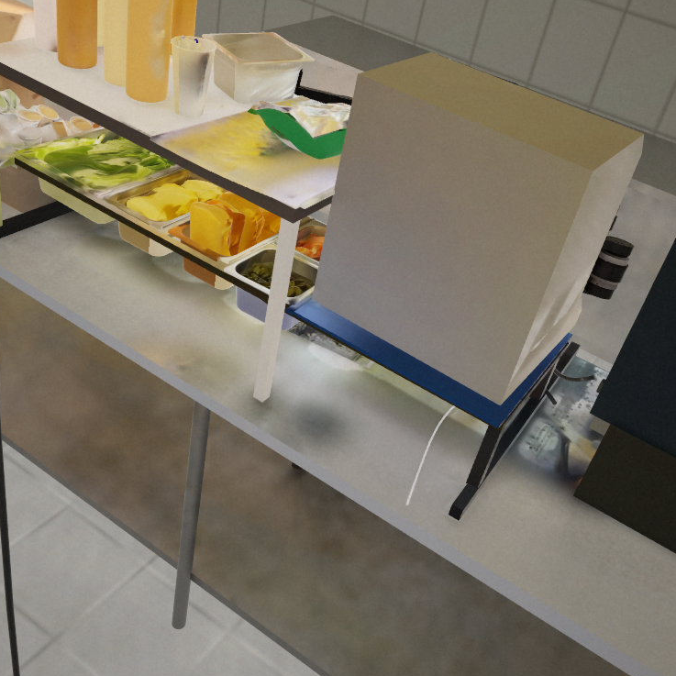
The camera sees the spot at pixel 179,522 at a depth of 7.4 ft.
The camera sees the rectangular container @ 252,69 at a depth of 5.6 ft.
The camera is separated from the dark orange sauce bottle @ 85,0 by 5.5 ft.
